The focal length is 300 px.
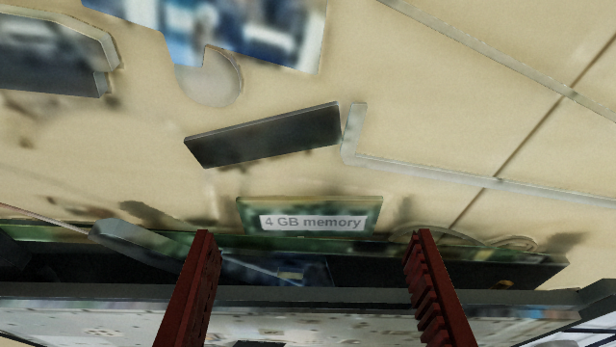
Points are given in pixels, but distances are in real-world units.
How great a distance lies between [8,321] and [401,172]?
246 mm

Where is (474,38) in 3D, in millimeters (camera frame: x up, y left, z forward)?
(40, -49, 88)

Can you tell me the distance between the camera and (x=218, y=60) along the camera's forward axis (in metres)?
0.090

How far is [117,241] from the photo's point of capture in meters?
0.127

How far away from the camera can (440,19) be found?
8.5cm

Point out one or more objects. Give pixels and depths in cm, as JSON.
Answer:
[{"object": "green ram stick", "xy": [303, 211], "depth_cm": 14.3}, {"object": "thin silver strip", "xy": [400, 167], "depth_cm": 12.4}, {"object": "black strip", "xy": [260, 141], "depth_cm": 11.3}, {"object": "thin grey rod", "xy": [457, 34], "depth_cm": 8.6}]

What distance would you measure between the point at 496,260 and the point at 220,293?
0.498 ft

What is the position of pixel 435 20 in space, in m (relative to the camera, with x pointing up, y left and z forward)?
(0.043, -0.036, 0.084)

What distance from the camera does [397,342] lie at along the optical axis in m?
0.210

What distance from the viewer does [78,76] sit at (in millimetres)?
91

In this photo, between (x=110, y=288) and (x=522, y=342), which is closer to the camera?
(x=110, y=288)

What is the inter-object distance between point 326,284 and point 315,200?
7.3cm

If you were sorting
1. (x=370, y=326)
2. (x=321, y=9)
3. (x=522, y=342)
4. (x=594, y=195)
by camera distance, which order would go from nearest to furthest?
(x=321, y=9) < (x=594, y=195) < (x=370, y=326) < (x=522, y=342)

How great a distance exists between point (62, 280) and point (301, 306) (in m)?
0.156

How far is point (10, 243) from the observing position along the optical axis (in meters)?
0.155

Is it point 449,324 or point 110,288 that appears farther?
point 110,288

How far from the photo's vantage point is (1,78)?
92 millimetres

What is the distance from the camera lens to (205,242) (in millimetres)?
112
